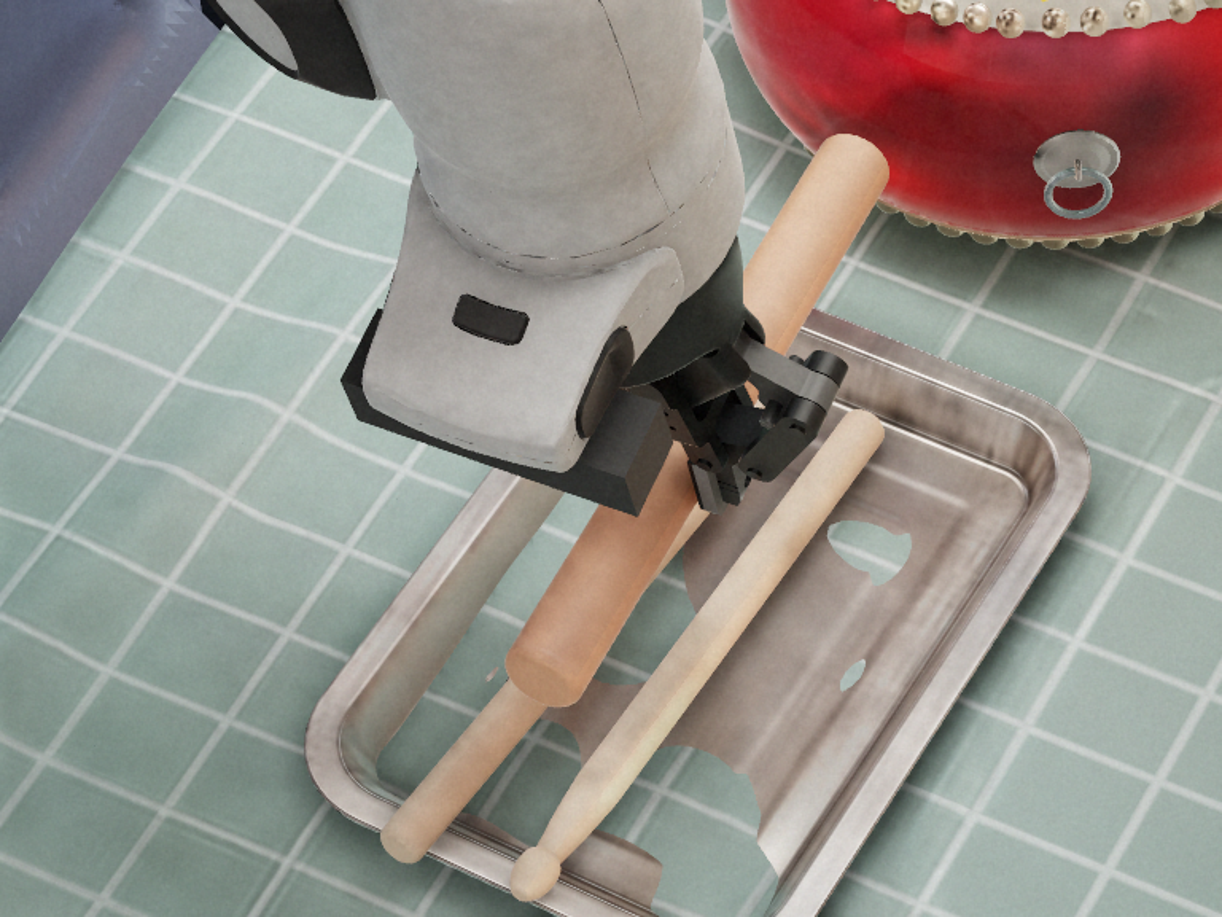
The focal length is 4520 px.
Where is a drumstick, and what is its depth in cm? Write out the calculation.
Position in the image: (502, 739)
Edges: (442, 757), (478, 788)
Size in the image = √((478 − 442)² + (788 − 757)²) = 48 px
Real size ≈ 1.5 cm
Depth = focal length × real size / size in the image = 4520 × 1.5 / 48 = 141.2 cm
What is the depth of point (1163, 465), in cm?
154.8
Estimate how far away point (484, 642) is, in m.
1.515
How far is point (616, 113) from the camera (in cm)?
118.2
